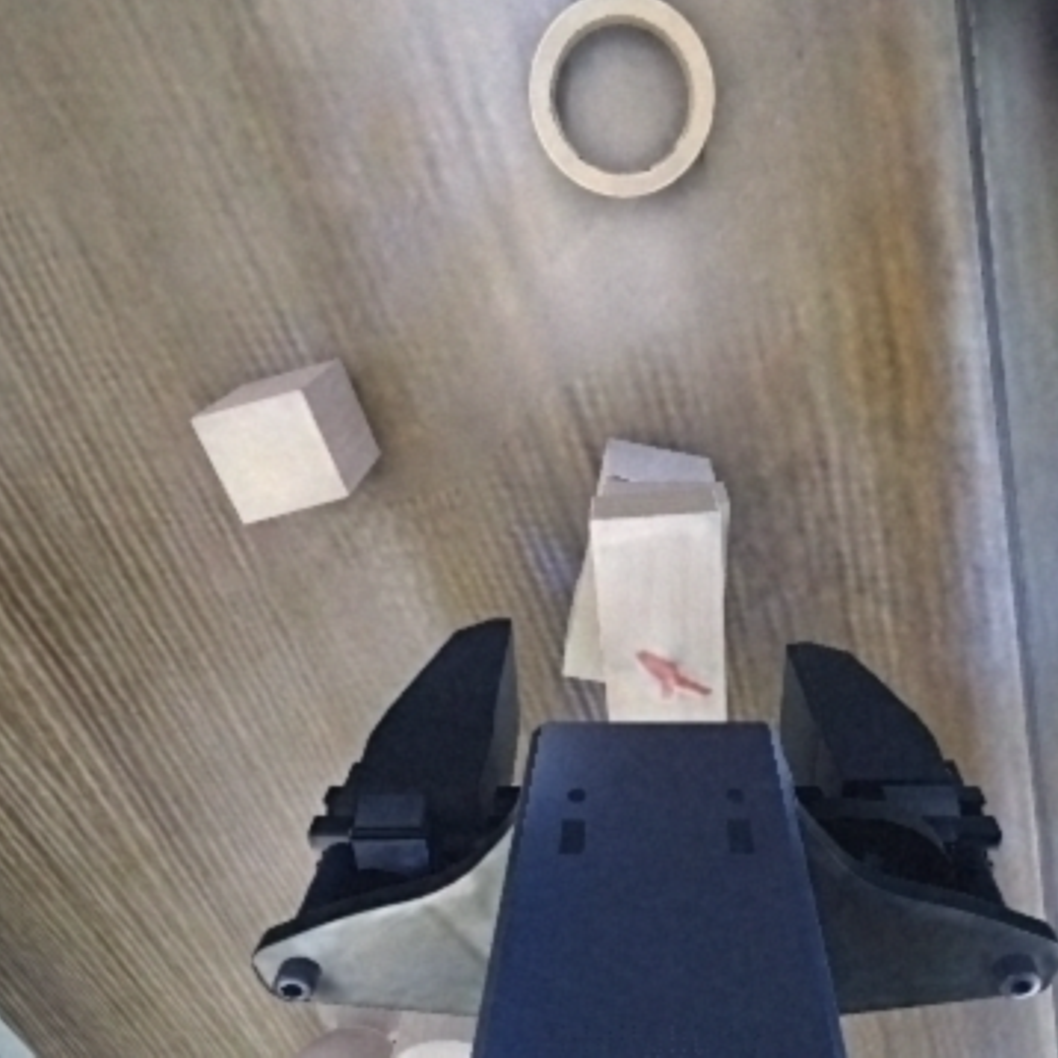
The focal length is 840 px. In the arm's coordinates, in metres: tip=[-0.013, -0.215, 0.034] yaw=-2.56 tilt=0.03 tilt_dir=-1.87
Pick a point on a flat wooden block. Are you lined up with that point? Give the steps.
Flat wooden block: pixel (648, 536)
Spot straight below the gripper: (646, 604)
Error right in the picture ~ 0.001 m
Error up in the picture ~ 0.017 m
Picture right, in the arm's axes = (cos(yaw), sin(yaw)) = (cos(-2.56), sin(-2.56)) = (-0.836, -0.549)
Picture up, in the arm's axes = (-sin(yaw), cos(yaw)) = (0.549, -0.836)
Move = error right * picture right + error up * picture up = 0.001 * (-0.836, -0.549) + 0.017 * (0.549, -0.836) = (0.008, -0.015) m
Goal = tip + move = (-0.013, -0.215) + (0.008, -0.015) = (-0.005, -0.230) m
Distance to move = sqrt(0.008**2 + (-0.015)**2) = 0.017 m
Lined up (within 0.02 m)? 0.017 < 0.02, so yes
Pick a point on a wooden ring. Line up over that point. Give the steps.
Wooden ring: pixel (560, 28)
Spot straight below the gripper: (646, 604)
Error right in the picture ~ -0.017 m
Error up in the picture ~ 0.118 m
Picture right, in the arm's axes = (cos(yaw), sin(yaw)) = (cos(-2.56), sin(-2.56)) = (-0.836, -0.549)
Picture up, in the arm's axes = (-sin(yaw), cos(yaw)) = (0.549, -0.836)
Move = error right * picture right + error up * picture up = -0.017 * (-0.836, -0.549) + 0.118 * (0.549, -0.836) = (0.079, -0.089) m
Goal = tip + move = (-0.013, -0.215) + (0.079, -0.089) = (0.066, -0.304) m
Distance to move = sqrt(0.079**2 + (-0.089)**2) = 0.119 m
Already lined up (within 0.02 m)? 0.119 >= 0.02, so no
